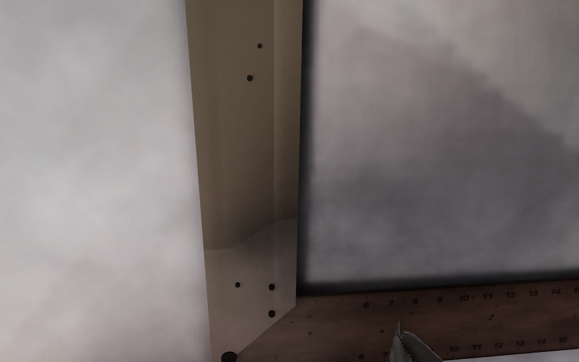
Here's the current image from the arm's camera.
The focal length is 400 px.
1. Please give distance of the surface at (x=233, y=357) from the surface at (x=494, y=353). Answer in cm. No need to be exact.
The 3D distance between the surface at (x=233, y=357) and the surface at (x=494, y=353) comes to 11 centimeters.
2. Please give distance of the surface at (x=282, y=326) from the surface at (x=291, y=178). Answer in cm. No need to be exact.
The 3D distance between the surface at (x=282, y=326) and the surface at (x=291, y=178) comes to 6 centimeters.
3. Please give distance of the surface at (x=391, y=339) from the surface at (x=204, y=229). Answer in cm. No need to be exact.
The 3D distance between the surface at (x=391, y=339) and the surface at (x=204, y=229) comes to 9 centimeters.
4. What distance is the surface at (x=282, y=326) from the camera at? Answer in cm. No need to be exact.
The depth at the surface at (x=282, y=326) is 15 centimeters.
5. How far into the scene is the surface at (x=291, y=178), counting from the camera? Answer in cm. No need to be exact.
Judging by eye, the surface at (x=291, y=178) is 13 centimeters from the camera.
